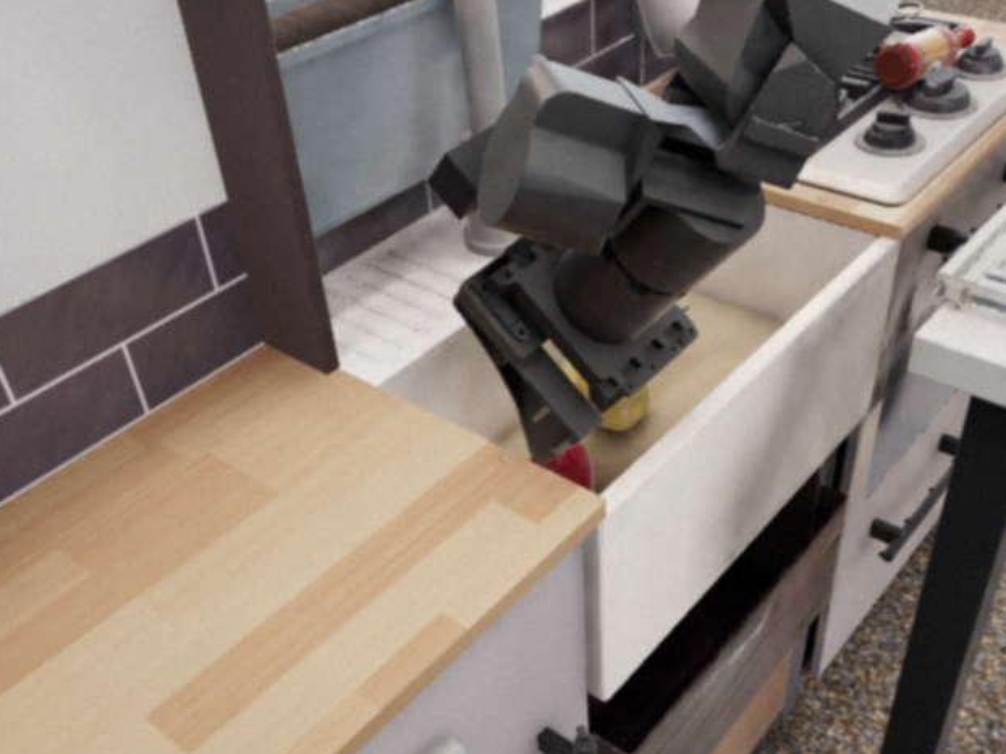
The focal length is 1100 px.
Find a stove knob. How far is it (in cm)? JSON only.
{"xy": [930, 93], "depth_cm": 80.5}
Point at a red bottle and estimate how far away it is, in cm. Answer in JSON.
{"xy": [909, 59], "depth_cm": 79.8}
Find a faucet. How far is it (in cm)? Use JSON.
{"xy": [482, 75], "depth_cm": 65.0}
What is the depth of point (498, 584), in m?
0.495
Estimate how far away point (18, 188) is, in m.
0.503
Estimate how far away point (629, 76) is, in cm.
89.4
